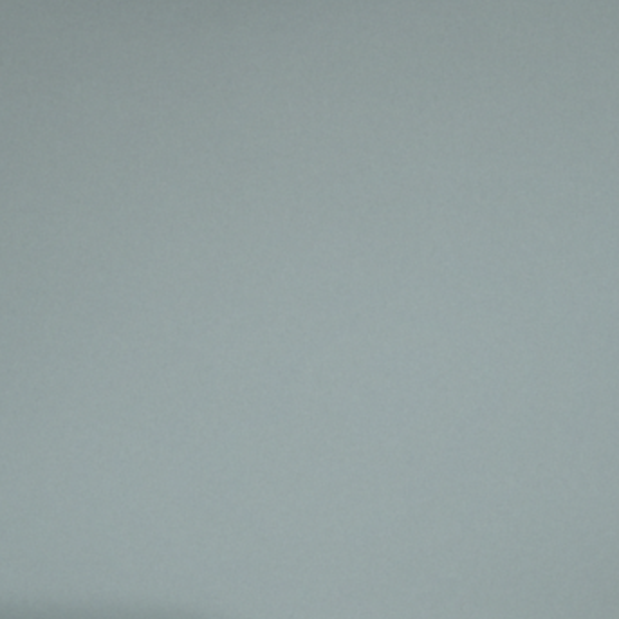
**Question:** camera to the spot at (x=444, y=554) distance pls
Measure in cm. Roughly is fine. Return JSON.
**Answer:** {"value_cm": 15}

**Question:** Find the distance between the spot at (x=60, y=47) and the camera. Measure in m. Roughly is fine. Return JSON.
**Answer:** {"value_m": 0.18}

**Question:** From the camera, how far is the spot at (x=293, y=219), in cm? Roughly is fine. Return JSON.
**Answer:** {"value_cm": 17}

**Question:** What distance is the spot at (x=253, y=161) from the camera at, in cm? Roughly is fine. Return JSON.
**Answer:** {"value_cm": 18}

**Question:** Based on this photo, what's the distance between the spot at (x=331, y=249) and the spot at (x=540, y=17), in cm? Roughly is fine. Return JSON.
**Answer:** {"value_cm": 5}

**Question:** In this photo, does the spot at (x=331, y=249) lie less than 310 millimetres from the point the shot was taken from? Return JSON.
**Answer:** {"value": true}

